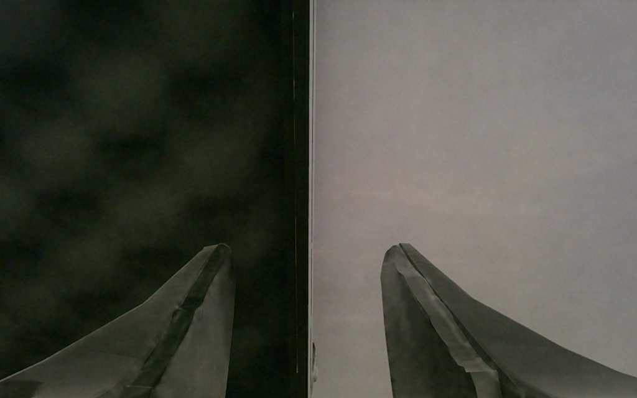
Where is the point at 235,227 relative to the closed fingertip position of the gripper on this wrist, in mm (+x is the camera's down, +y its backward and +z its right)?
(0, -26, -16)

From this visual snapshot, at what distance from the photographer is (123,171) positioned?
15.9cm

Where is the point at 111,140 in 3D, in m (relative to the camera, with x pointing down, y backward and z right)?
(-0.011, -0.150, -0.041)

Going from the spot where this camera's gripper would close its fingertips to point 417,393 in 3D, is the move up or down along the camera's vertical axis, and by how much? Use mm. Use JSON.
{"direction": "down", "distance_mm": 23}

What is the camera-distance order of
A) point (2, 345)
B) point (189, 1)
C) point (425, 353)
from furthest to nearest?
point (2, 345)
point (189, 1)
point (425, 353)

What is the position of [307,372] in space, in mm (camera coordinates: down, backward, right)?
(40, -176, -2)

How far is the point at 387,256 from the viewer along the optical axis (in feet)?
0.471

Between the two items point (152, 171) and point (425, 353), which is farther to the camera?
point (152, 171)

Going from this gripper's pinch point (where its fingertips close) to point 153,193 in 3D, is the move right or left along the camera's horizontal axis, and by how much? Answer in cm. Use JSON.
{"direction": "left", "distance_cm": 3.2}

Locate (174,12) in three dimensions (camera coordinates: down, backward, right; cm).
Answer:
(-3.2, -13.1, -2.5)

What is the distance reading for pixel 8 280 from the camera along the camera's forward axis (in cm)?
18.3

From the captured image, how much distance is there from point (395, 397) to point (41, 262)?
9.0 cm

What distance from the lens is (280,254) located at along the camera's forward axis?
0.551ft

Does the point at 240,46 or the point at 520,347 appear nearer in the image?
the point at 520,347

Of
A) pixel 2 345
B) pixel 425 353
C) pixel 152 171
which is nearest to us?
pixel 425 353

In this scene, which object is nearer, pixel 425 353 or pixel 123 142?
pixel 425 353

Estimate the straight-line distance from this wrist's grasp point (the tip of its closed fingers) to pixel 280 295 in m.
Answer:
0.043

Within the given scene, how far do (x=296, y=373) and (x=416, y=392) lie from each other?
67mm

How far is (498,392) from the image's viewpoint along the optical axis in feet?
0.261

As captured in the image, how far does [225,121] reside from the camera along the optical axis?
15.0 cm

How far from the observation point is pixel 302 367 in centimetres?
17.4

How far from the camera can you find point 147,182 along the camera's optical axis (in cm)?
16.1

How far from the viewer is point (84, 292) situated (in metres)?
0.179

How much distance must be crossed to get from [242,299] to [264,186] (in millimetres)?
34

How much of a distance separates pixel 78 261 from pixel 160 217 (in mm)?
26

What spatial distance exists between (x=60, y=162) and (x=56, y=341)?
66 mm
